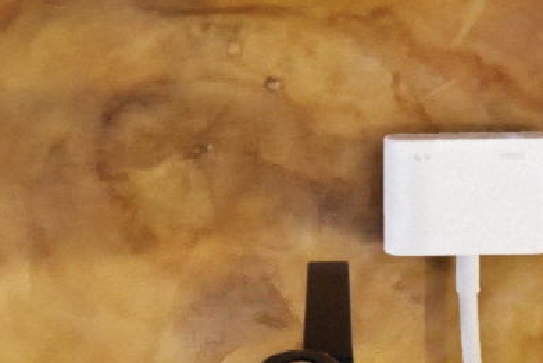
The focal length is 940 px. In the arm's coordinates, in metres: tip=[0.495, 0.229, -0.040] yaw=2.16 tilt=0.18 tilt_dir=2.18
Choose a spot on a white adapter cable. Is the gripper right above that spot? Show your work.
White adapter cable: pixel (508, 189)
Going straight down, the gripper lands at: (425, 228)
Error right in the image ≈ 0.018 m
Error up in the image ≈ 0.009 m
Image right, in the arm's axes = (cos(yaw), sin(yaw)) = (cos(2.16), sin(2.16)) = (-0.556, 0.831)
Image up, in the arm's axes = (-sin(yaw), cos(yaw)) = (-0.831, -0.556)
Move = error right · image right + error up · image up = 0.018 · (-0.556, 0.831) + 0.009 · (-0.831, -0.556) = (-0.017, 0.010) m
Target = tip + move = (0.495, 0.229) + (-0.017, 0.010) = (0.478, 0.239) m
Distance to move = √((-0.017)² + 0.010²) = 0.01972 m
Lined up (within 0.02 m)? 0.01972 < 0.02, so yes
